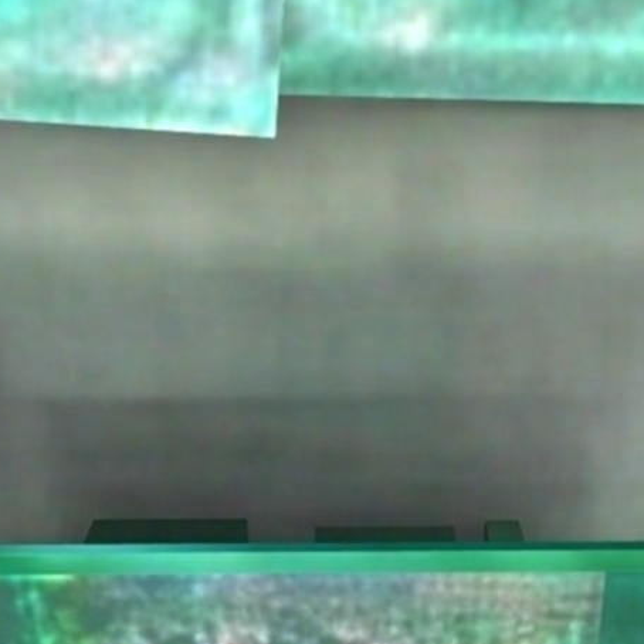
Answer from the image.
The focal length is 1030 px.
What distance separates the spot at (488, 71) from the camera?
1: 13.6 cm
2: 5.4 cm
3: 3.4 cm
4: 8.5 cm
4
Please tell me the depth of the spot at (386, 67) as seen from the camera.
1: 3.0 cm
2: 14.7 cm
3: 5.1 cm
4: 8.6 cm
4
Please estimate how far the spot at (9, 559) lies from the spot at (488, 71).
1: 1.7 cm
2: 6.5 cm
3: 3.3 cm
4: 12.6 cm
2
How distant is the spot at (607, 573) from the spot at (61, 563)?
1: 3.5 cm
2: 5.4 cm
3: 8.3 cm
2
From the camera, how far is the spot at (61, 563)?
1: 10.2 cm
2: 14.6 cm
1
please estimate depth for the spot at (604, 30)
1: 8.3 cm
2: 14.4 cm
1
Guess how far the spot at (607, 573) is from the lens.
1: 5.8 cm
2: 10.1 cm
2
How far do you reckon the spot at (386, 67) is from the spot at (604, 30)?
1.8 cm
